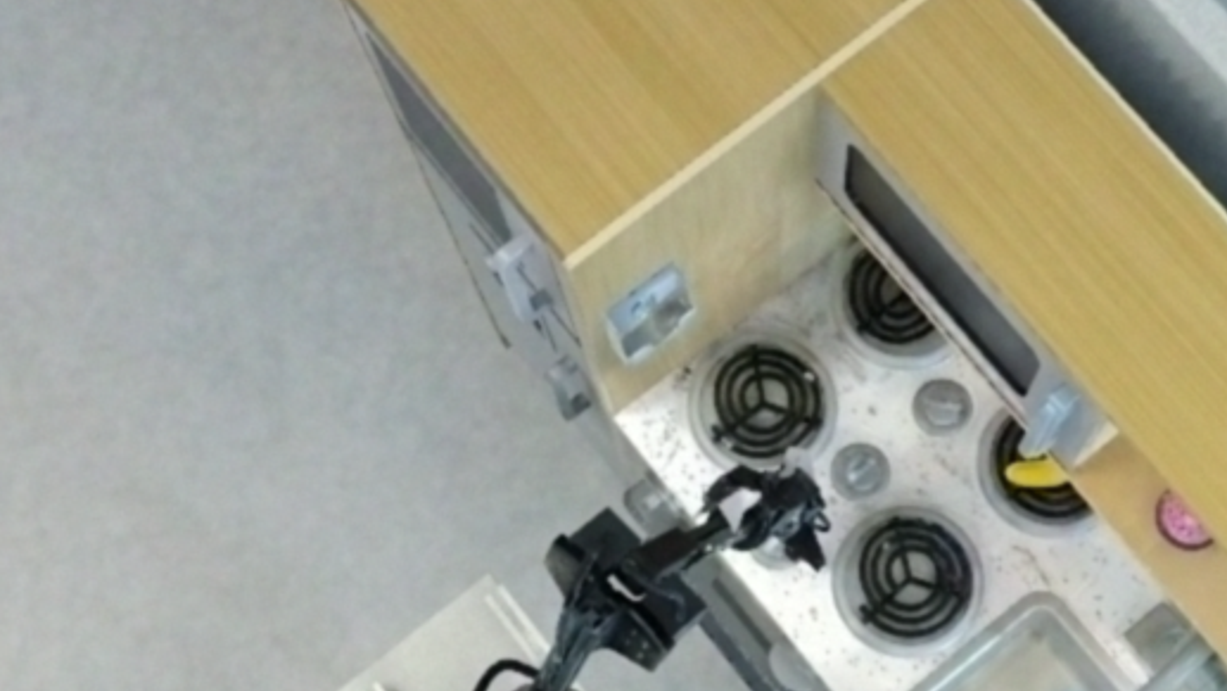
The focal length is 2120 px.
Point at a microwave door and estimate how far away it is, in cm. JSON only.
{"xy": [993, 331], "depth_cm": 159.5}
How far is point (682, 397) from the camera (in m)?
1.921
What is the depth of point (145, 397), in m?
2.559
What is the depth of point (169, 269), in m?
2.602
